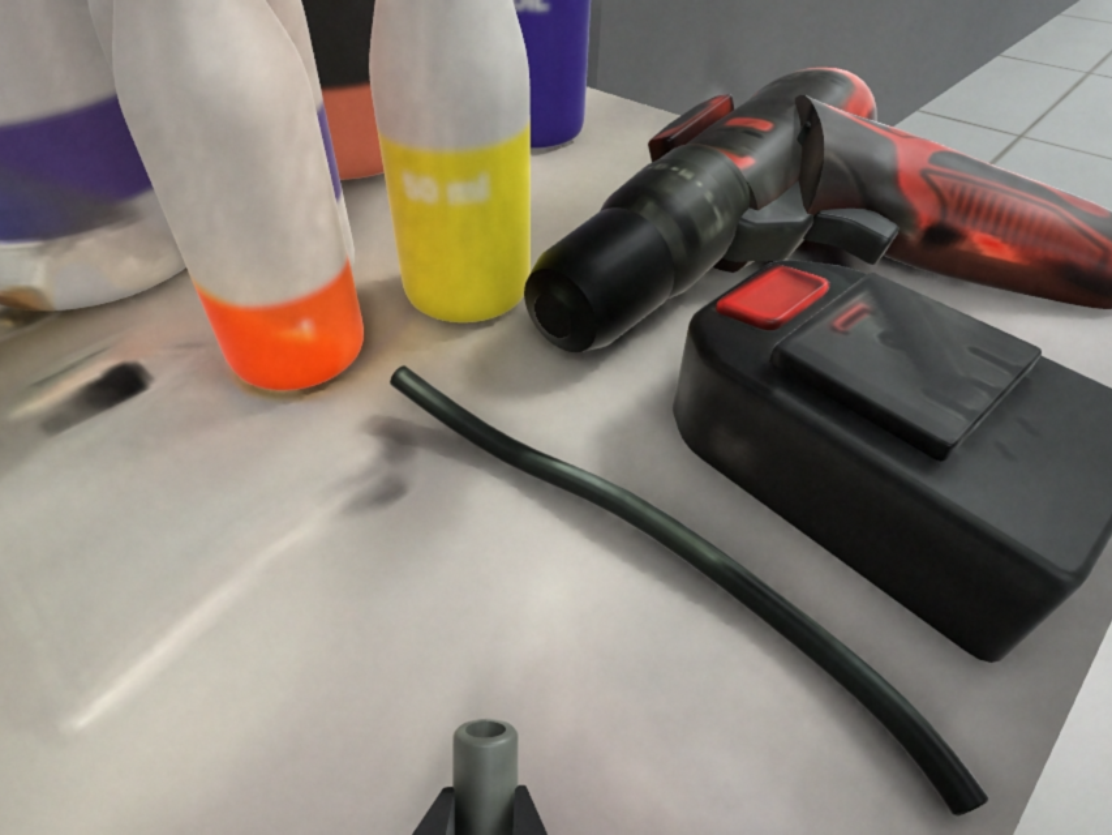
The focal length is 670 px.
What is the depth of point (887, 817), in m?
0.134
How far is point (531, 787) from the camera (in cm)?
13.9
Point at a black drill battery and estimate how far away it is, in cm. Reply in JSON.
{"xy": [879, 392], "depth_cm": 16.1}
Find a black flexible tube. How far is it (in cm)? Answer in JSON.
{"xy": [419, 390], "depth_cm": 20.5}
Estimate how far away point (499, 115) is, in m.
0.200
